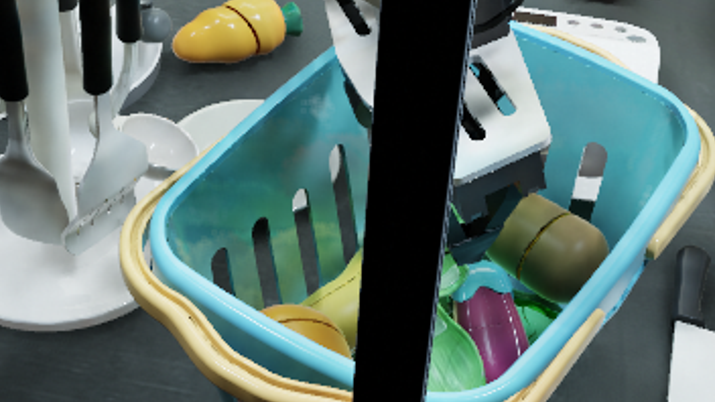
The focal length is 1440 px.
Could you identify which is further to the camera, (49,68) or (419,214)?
(49,68)

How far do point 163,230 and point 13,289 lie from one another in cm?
16.9

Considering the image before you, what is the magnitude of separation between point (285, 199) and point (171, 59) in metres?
0.237

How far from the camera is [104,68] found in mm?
661

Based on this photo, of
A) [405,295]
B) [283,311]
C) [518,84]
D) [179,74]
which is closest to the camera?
[405,295]

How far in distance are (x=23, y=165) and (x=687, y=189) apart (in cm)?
31.1

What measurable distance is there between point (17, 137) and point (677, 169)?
0.304 metres

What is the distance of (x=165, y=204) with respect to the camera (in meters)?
0.609

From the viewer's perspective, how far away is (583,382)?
2.365ft

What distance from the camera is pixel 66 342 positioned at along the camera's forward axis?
72.2 cm

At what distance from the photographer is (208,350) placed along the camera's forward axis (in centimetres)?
55.3

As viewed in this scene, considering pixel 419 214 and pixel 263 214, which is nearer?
pixel 419 214

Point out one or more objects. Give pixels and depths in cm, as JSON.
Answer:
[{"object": "teal basket", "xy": [202, 187], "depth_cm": 62.7}, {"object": "toy turner", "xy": [17, 175], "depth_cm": 69.5}]

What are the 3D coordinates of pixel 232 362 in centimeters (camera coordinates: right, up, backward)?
(-4.8, -6.2, -55.5)

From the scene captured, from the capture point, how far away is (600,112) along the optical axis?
70.7 cm

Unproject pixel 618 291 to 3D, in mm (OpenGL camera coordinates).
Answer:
(109, -38, -608)

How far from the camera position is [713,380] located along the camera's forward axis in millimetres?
719

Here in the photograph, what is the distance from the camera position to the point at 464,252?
639 millimetres
